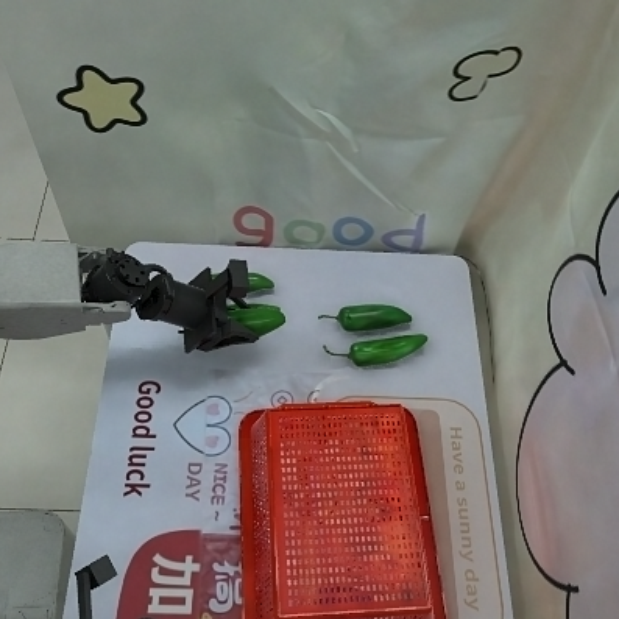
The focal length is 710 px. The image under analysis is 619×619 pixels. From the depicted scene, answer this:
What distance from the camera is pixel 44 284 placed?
0.81 metres

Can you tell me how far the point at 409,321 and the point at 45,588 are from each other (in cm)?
88.6

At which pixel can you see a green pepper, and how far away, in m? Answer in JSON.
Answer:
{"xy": [371, 312], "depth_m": 1.115}

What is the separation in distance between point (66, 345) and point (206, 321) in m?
1.12

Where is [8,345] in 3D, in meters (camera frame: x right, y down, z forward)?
(-0.815, 0.098, 1.903)

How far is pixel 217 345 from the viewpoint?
974mm

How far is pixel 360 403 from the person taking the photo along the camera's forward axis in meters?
1.06

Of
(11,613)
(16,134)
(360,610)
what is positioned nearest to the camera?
(360,610)

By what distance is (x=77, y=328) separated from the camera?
861 mm

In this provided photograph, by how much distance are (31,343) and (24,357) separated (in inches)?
1.78

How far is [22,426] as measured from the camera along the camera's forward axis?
1785mm

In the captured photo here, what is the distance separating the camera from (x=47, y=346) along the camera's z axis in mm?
1909

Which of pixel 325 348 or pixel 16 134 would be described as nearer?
pixel 325 348

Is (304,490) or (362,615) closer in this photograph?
(362,615)

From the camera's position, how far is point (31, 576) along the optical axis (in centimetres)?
137.5

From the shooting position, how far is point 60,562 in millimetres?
1392

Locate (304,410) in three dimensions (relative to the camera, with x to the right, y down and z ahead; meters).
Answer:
(-0.007, 0.138, 0.958)

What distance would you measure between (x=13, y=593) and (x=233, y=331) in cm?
82.3
